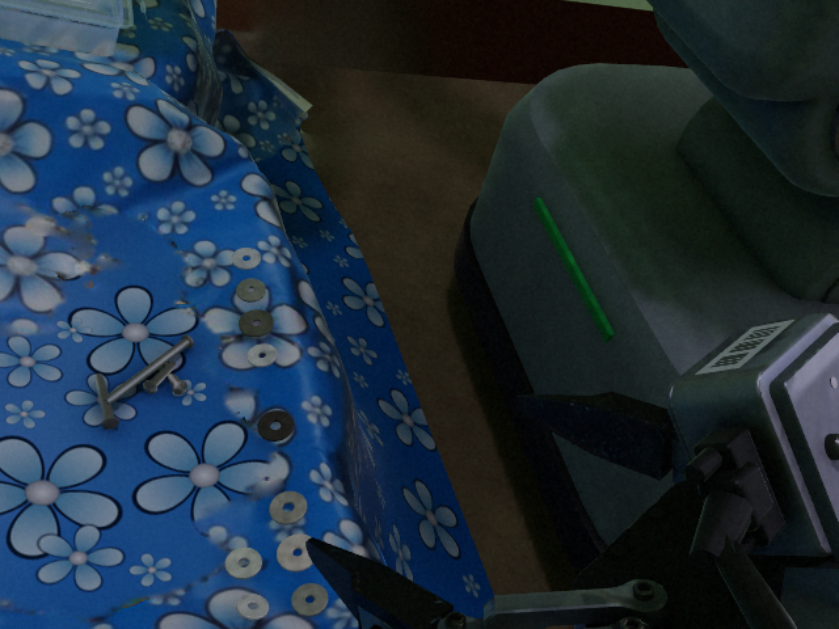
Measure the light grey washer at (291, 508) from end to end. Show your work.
Physical size ~ 1.8 cm
Opposite edges: (269, 508), (306, 508)
Apparent size = 306 - 269 = 37 px
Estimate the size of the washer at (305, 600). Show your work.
Physical size ~ 1.6 cm
Opposite edges: (291, 600), (327, 600)
Apparent size = 327 - 291 = 36 px
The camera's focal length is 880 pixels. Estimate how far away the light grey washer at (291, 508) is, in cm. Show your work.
Distance from the camera = focal length * physical size / apparent size = 880 * 1.8 / 37 = 42.8 cm
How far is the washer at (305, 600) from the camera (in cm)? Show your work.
Distance from the camera = focal length * physical size / apparent size = 880 * 1.6 / 36 = 39.1 cm
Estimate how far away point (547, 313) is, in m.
0.711
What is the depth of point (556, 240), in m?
0.694
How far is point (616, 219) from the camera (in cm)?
66.5
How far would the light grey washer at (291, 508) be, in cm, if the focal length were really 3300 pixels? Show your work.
Distance from the camera = focal length * physical size / apparent size = 3300 * 1.8 / 37 = 160.5 cm
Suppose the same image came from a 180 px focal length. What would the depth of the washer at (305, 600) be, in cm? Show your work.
Distance from the camera = focal length * physical size / apparent size = 180 * 1.6 / 36 = 8.0 cm
